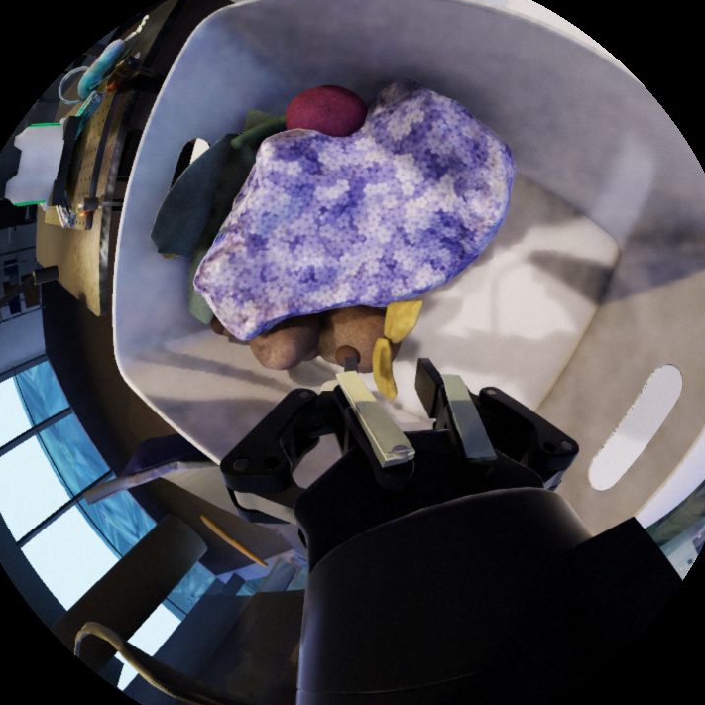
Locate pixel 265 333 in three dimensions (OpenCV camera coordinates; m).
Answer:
(-0.061, -0.013, 0.189)

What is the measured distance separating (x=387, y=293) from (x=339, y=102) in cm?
14.2

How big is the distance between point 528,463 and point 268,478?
0.10 metres

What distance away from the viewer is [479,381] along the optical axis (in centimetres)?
25.4

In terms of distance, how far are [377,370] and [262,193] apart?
146 mm

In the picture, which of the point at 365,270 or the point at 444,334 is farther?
the point at 444,334

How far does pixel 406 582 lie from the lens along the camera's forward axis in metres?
0.03

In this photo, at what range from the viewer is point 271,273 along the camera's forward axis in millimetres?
170

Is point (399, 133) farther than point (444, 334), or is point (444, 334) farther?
point (444, 334)

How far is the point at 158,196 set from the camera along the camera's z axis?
5.62 inches

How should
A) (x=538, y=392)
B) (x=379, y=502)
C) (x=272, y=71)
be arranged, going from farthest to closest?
(x=538, y=392)
(x=272, y=71)
(x=379, y=502)

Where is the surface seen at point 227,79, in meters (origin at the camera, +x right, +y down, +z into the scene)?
(-0.092, -0.207, 0.121)

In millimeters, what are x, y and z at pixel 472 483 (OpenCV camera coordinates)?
(39, 42, 77)

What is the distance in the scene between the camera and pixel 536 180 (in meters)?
0.17

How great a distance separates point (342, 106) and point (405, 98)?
42 millimetres

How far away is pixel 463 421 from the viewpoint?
0.297ft

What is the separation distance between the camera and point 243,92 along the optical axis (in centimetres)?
14.2

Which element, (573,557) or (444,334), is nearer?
(573,557)

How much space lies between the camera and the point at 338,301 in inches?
7.45

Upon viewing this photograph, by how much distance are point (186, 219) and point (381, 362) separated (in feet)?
0.57

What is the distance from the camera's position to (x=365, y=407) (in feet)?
0.32

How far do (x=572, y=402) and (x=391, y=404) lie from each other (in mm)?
182

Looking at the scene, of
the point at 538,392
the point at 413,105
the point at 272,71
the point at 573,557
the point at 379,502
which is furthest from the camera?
the point at 538,392
